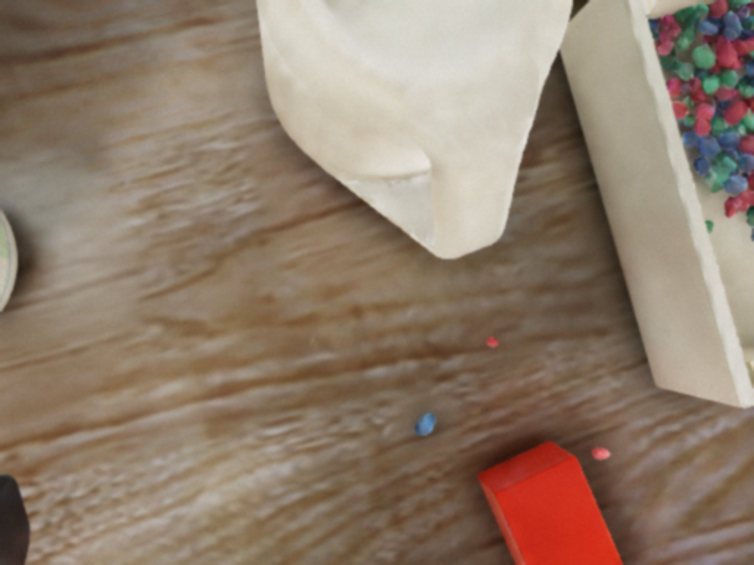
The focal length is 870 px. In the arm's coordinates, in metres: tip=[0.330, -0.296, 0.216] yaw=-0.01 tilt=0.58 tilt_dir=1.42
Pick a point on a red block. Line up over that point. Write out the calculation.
Red block: pixel (527, 487)
Going straight down, the gripper lands at: (330, 365)
Gap right in the image ≈ 0.062 m
Gap up in the image ≈ -0.036 m
Image right, in the arm's axes = (cos(yaw), sin(yaw)) = (cos(-0.01), sin(-0.01)) = (1.000, -0.010)
Image up, in the arm's axes = (-sin(yaw), cos(yaw)) = (0.010, 1.000)
Move = gap right · image right + gap up · image up = 0.062 · (1.000, -0.010) + (-0.036) · (0.010, 1.000) = (0.062, -0.037) m
New position = tip + move = (0.330, -0.296) + (0.062, -0.037) = (0.392, -0.333) m
Length of the move = √(0.062² + (-0.037)²) = 0.072 m
Already lined up (within 0.02 m)? 0.072 ≥ 0.02, so no
